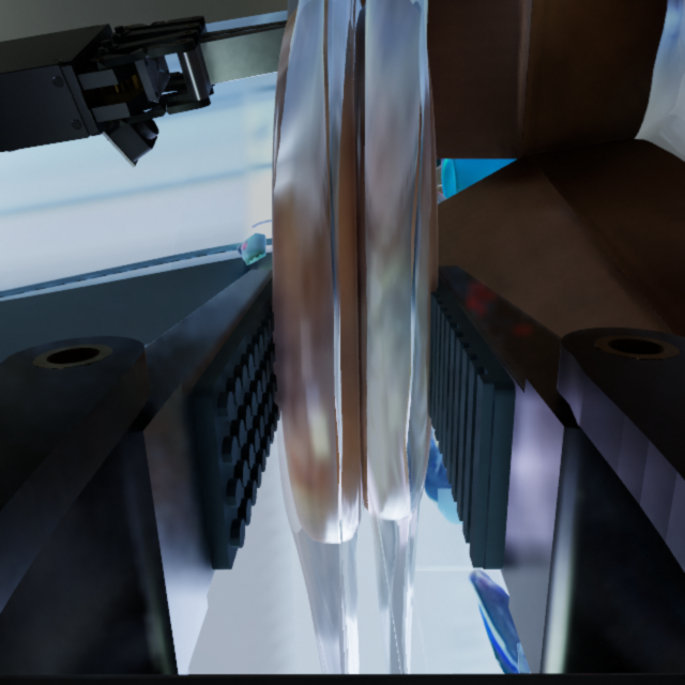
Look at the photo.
estimated depth of the spot at (463, 165) = 742 millimeters
camera-nearest of the spot at (498, 94) and the spot at (339, 191) = The spot at (339, 191)
the spot at (356, 155) depth estimate = 99 millimeters
measured depth of the spot at (475, 78) = 289 millimeters
